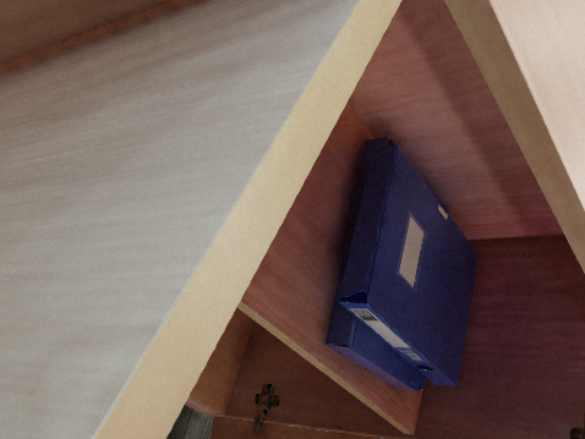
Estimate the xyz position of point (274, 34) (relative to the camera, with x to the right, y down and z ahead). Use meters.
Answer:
(-0.007, -0.070, 0.263)

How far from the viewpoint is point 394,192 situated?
0.932 m

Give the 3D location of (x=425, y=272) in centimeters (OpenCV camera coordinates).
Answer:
(19.1, 7.6, 99.3)

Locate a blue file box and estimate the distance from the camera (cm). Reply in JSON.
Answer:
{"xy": [427, 268], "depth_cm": 100.1}

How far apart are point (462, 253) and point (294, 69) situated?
92.3 centimetres

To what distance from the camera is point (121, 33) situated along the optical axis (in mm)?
377

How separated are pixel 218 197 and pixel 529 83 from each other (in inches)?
8.12

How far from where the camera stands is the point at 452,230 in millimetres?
1081

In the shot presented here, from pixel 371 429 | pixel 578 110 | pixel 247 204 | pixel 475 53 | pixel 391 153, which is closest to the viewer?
pixel 247 204

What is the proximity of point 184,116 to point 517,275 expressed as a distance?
101.1cm

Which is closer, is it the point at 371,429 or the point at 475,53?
the point at 475,53

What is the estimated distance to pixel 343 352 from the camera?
926 mm

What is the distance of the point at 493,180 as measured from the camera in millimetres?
1077

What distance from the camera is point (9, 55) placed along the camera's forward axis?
430mm

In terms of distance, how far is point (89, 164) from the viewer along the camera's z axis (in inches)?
10.12

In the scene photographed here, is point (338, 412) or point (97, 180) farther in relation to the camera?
point (338, 412)

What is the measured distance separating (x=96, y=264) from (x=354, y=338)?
0.724 meters

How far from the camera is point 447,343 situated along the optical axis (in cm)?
104.0
